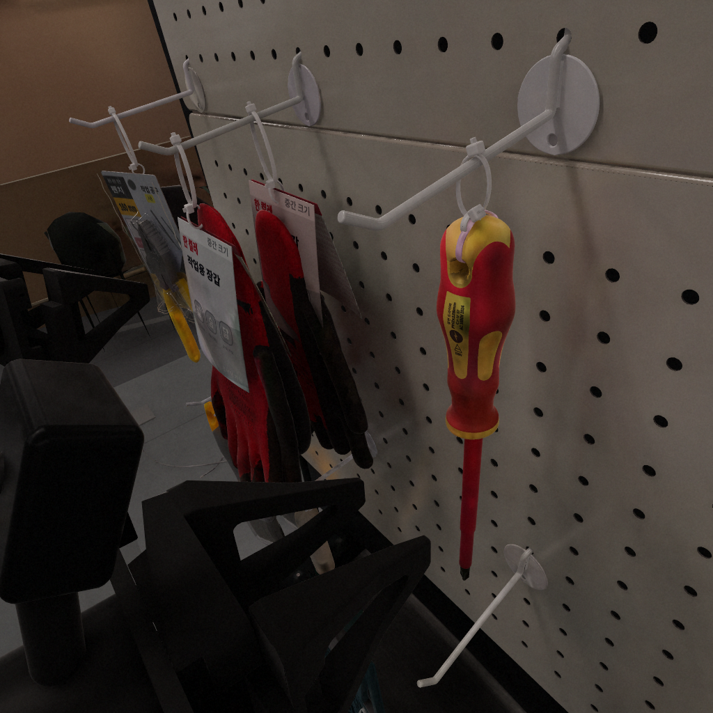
**For this image, determine the depth of the pliers seen at (165, 248).**
0.457 m

**Point (448, 208) vs point (214, 596): is the first one nearer the camera?**
Nope

**What's the distance from my viewpoint to point (646, 432)?**
0.227 m

**depth check: point (129, 700) vs point (526, 317), which is farther**
Point (526, 317)

**Give the 3D distance separating the pliers seen at (165, 248) and point (526, 317).**
0.328 m

**From the camera, how far is point (306, 429)?**
0.352 m

**Calculate the distance from point (214, 596) to point (129, 700).**
0.032 m

**What's the z-distance of point (348, 392) from the camera?**
0.345 m

